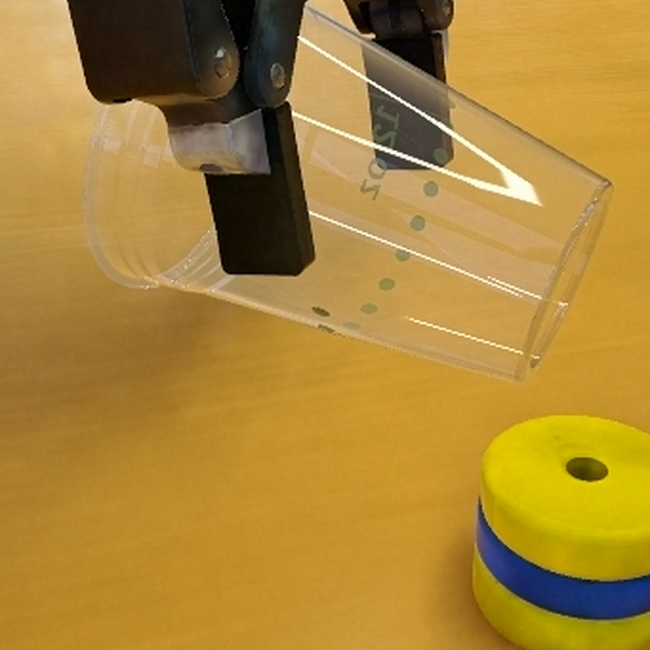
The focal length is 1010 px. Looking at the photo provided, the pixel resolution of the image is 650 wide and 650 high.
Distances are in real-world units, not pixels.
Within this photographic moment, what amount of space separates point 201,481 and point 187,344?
0.197 ft

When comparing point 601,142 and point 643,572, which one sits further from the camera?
point 601,142

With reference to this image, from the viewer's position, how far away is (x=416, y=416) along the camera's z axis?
24.6 cm

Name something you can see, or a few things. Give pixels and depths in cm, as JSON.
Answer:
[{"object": "blue disc", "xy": [555, 586], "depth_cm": 17.2}, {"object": "yellow disc", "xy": [580, 473], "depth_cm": 18.5}]

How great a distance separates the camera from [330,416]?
24.6 cm

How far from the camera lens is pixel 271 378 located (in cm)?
26.1

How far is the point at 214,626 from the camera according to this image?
18.8 centimetres

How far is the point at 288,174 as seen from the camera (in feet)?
0.696

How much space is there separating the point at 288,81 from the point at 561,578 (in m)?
0.108

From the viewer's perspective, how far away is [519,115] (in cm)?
46.1

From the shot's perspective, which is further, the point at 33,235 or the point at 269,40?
the point at 33,235

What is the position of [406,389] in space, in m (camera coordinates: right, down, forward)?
(0.021, 0.016, 0.256)

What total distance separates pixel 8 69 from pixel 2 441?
0.343 meters

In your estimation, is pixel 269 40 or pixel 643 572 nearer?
pixel 643 572

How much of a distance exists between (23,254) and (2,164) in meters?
0.089

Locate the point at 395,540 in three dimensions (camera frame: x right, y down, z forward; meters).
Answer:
(0.014, 0.043, 0.208)

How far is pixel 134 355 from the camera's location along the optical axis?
0.889 feet

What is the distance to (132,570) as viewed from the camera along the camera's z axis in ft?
0.657
